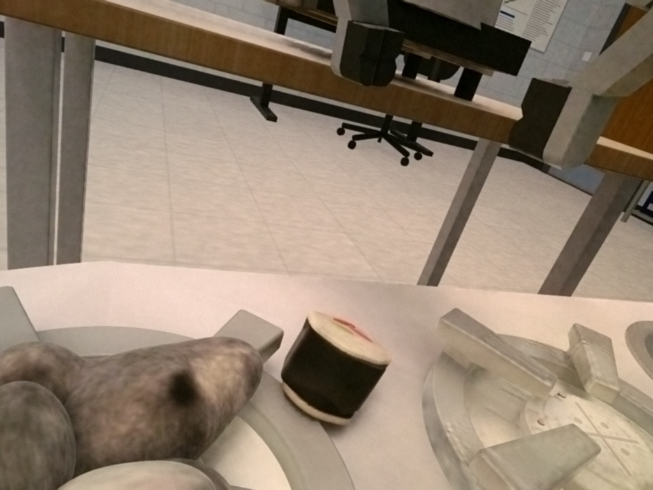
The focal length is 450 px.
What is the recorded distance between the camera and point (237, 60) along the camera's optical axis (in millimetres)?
264

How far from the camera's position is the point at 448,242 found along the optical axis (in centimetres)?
87.7

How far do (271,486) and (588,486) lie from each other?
0.103m

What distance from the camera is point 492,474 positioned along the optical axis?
12.2 centimetres

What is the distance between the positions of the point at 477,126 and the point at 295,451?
0.940ft

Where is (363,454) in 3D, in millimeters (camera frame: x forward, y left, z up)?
(144, -12, -67)

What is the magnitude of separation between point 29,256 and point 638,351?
454 millimetres

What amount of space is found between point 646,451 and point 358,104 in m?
0.238

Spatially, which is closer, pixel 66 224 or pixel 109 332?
pixel 109 332

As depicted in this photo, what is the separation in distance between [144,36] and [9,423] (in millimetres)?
227

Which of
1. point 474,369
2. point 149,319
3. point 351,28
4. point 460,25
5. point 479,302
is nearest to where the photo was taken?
point 351,28

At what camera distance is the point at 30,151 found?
0.341 meters

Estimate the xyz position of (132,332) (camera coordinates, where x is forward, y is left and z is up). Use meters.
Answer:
(0.149, 0.065, -0.029)

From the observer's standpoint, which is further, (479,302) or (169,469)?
(479,302)

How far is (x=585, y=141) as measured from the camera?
0.106 m

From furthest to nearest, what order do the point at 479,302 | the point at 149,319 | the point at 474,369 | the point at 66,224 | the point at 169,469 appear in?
1. the point at 66,224
2. the point at 479,302
3. the point at 474,369
4. the point at 149,319
5. the point at 169,469

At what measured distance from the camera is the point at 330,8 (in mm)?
303

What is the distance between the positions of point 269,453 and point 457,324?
0.094 m

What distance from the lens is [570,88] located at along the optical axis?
0.099 meters

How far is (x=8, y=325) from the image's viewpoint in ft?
0.388

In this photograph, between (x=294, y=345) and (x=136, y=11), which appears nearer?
(x=294, y=345)

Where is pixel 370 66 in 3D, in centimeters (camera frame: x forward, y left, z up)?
(14.6, -1.4, 5.8)

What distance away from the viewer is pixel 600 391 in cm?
18.2
